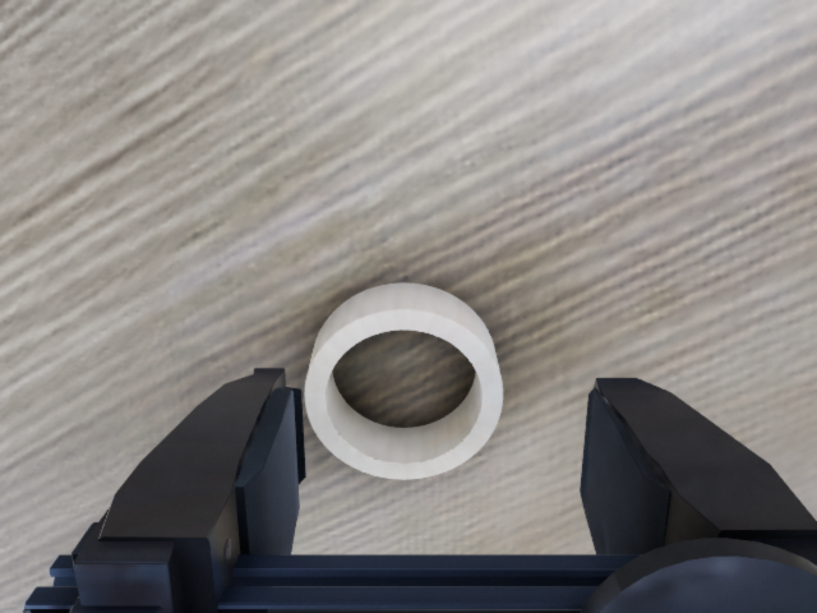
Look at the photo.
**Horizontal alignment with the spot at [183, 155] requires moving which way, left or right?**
left

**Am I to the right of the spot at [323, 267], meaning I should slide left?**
yes

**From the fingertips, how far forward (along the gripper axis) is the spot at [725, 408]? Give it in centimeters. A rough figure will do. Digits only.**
4

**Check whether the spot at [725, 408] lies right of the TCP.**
yes

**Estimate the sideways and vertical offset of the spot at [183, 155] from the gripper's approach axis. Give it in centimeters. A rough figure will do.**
left by 5, up by 5

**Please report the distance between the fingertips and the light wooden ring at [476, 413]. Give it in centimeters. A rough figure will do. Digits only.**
3

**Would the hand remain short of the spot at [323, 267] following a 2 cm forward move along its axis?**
yes

